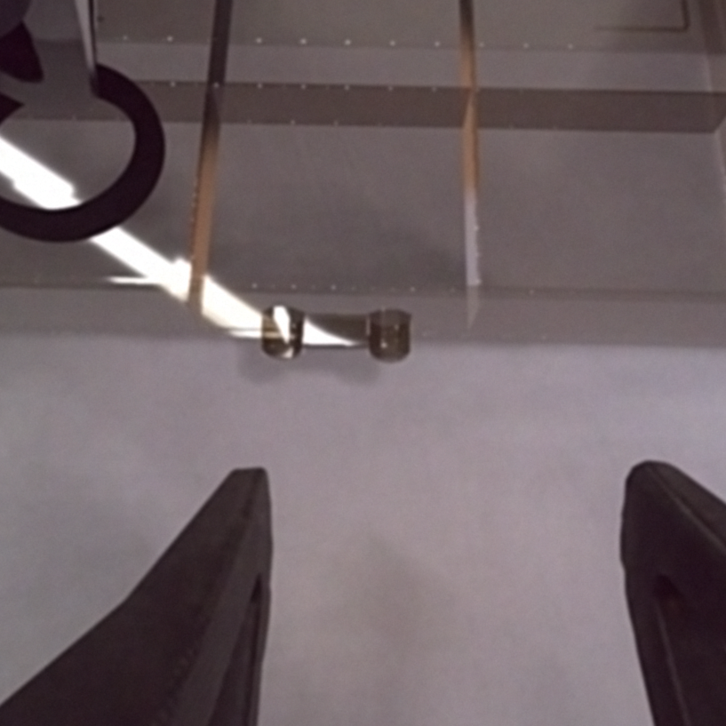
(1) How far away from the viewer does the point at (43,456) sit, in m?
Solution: 0.185 metres
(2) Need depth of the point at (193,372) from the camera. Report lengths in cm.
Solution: 19.3 centimetres
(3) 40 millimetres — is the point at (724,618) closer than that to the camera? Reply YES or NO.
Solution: NO
